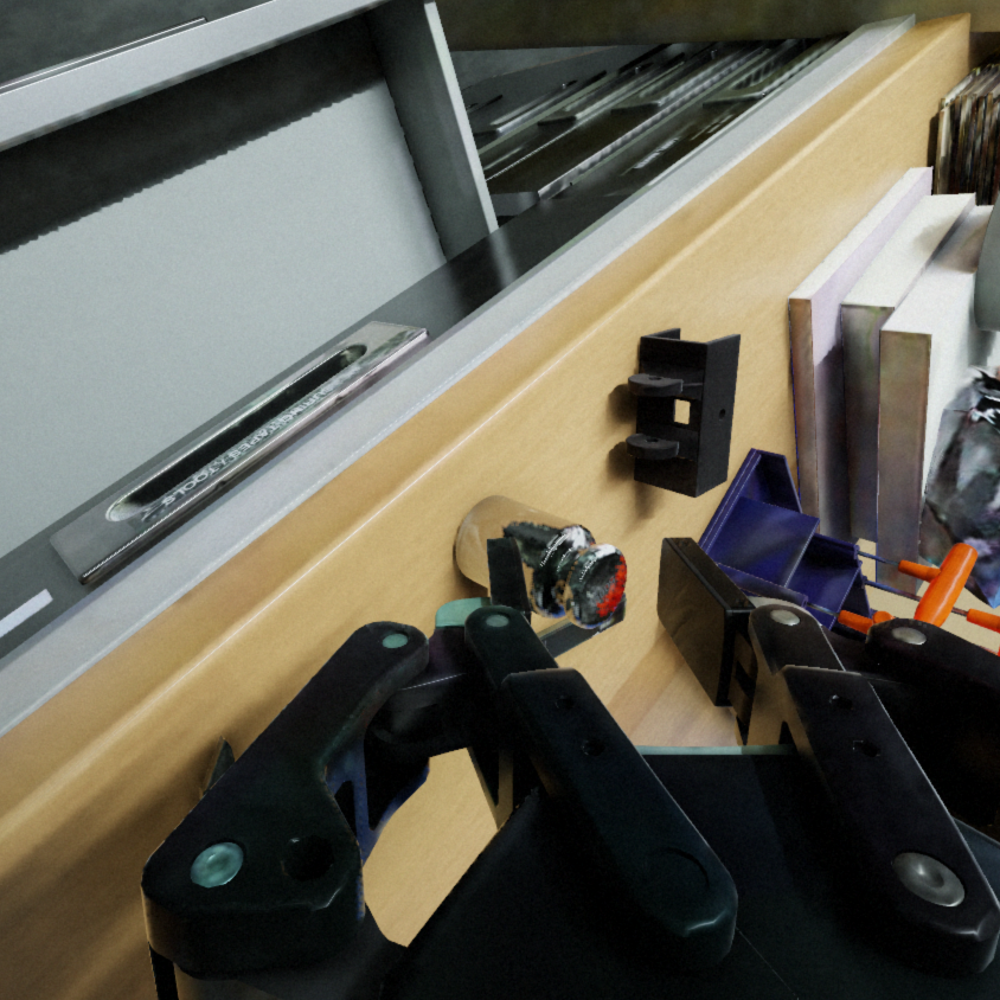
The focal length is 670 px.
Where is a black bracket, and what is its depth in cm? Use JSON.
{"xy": [672, 443], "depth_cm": 31.9}
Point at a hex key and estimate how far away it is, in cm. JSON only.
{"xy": [941, 589], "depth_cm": 37.0}
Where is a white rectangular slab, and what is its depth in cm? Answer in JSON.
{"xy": [922, 378], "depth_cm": 41.2}
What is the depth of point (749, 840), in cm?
7.8
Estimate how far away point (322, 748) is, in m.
0.090
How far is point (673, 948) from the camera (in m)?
0.062
